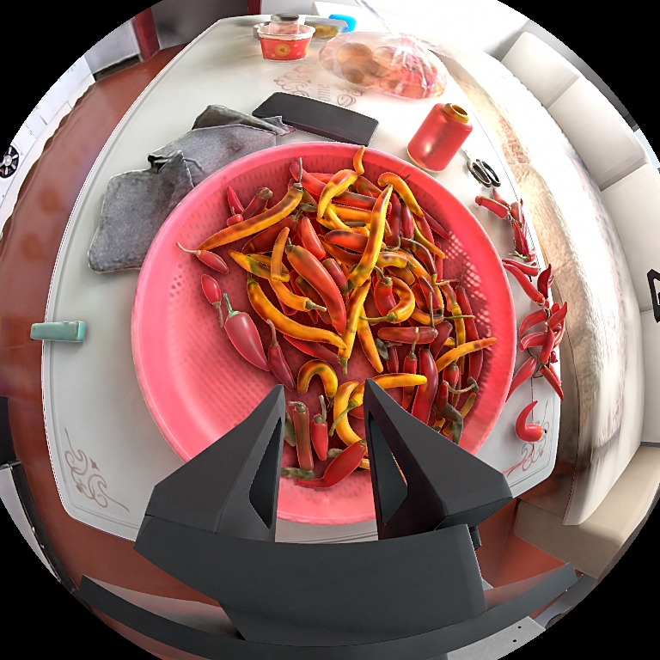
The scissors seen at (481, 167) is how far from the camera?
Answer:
306 mm.
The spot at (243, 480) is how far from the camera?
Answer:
53 mm.
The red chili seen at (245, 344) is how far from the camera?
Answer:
195 mm.
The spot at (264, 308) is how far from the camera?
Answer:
206 mm.
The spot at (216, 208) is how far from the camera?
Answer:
214 mm.
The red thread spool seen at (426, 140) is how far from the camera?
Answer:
244 mm.
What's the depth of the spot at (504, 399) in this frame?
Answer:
203 mm.
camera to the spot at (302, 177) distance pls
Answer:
217 mm.
